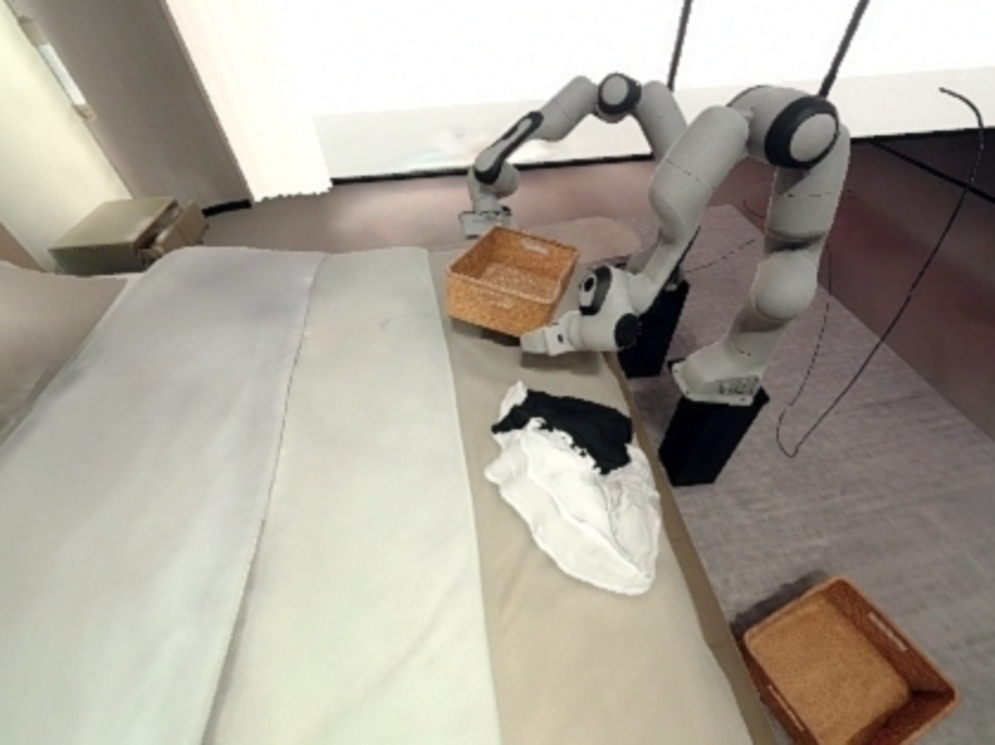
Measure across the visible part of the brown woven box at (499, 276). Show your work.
Real size ≈ 31.1 cm
Edge pixels: (451, 262), (562, 296)
Apparent size = √((562 − 451)² + (296 − 262)²) = 116 px
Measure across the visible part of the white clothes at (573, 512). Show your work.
Real size ≈ 40.4 cm
Edge pixels: (510, 431), (637, 595)
Apparent size = √((637 − 510)² + (595 − 431)²) = 207 px
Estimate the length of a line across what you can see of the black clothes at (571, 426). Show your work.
Real size ≈ 27.9 cm
Edge pixels: (513, 404), (626, 448)
Apparent size = √((626 − 513)² + (448 − 404)²) = 121 px
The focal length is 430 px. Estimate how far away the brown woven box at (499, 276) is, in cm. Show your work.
Depth = focal length × real size / apparent size = 430 × 31.1 / 116 = 115.3 cm
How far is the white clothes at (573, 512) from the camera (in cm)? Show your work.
Depth = focal length × real size / apparent size = 430 × 40.4 / 207 = 83.9 cm
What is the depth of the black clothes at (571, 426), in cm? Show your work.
Depth = focal length × real size / apparent size = 430 × 27.9 / 121 = 99.1 cm
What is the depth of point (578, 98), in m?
1.25
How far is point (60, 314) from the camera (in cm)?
137.0
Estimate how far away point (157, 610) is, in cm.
75.6
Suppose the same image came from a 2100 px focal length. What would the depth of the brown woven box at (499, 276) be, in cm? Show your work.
Depth = focal length × real size / apparent size = 2100 × 31.1 / 116 = 563.0 cm
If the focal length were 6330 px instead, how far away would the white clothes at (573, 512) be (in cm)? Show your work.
Depth = focal length × real size / apparent size = 6330 × 40.4 / 207 = 1235.4 cm
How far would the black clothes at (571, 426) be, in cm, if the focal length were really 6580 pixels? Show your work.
Depth = focal length × real size / apparent size = 6580 × 27.9 / 121 = 1517.2 cm
